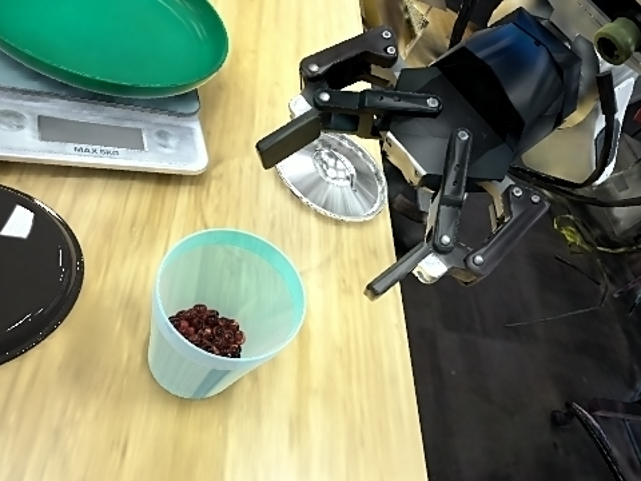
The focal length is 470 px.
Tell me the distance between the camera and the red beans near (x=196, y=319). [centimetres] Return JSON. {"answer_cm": 28.3}
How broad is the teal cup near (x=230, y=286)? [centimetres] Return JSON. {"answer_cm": 7.2}
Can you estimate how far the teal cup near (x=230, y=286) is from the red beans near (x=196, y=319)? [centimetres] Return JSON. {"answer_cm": 2.8}
